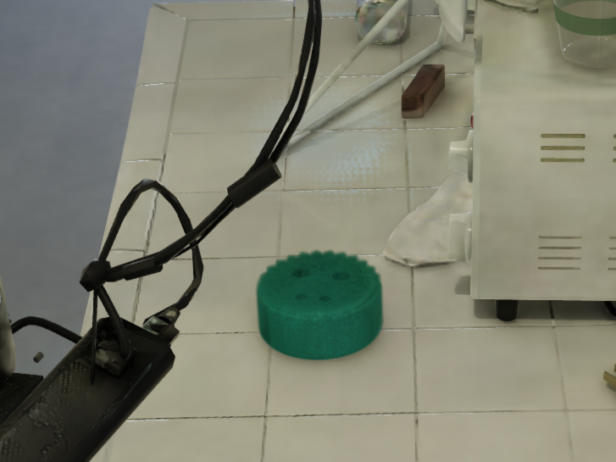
What is the distance between the camera and the green round sponge at x=323, y=311 (feet)? Round it. Digits only.
5
Check whether the green round sponge at x=323, y=311 measures more than 0.5 feet from side to side. Write 1 for yes and 0 for no.
0
